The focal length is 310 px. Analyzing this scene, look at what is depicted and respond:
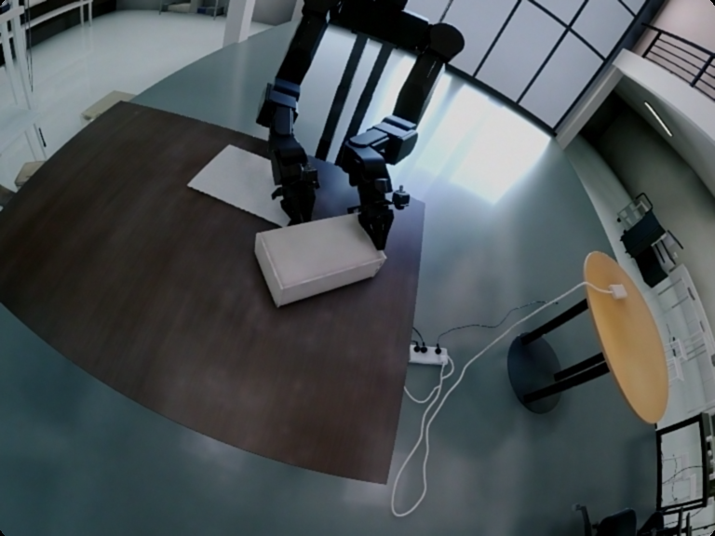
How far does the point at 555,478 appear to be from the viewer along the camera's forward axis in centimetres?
129.4

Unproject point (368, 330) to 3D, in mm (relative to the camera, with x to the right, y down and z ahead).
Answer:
(23, 134, 644)

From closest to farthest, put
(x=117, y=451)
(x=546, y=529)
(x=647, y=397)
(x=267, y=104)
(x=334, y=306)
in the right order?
(x=334, y=306) < (x=267, y=104) < (x=117, y=451) < (x=647, y=397) < (x=546, y=529)

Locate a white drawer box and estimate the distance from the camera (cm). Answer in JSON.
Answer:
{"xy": [349, 247], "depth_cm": 65.7}

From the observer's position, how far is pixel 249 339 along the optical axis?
0.55 metres

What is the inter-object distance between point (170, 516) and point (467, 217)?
8.549 feet

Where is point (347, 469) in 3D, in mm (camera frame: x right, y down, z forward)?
(-18, 367, 473)

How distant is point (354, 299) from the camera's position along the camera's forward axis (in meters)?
0.68

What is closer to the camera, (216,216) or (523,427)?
(216,216)

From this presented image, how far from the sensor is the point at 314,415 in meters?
0.51

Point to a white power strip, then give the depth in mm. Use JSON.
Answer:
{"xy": [429, 354], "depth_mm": 1487}

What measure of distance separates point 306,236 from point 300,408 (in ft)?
1.14

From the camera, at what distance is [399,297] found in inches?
28.28

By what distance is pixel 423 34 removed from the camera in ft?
2.35

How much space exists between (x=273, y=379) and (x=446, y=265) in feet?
5.19

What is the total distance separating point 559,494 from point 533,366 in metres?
0.91

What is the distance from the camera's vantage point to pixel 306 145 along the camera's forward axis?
2120 millimetres

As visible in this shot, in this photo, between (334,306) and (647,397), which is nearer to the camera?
(334,306)

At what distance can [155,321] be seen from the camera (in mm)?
496
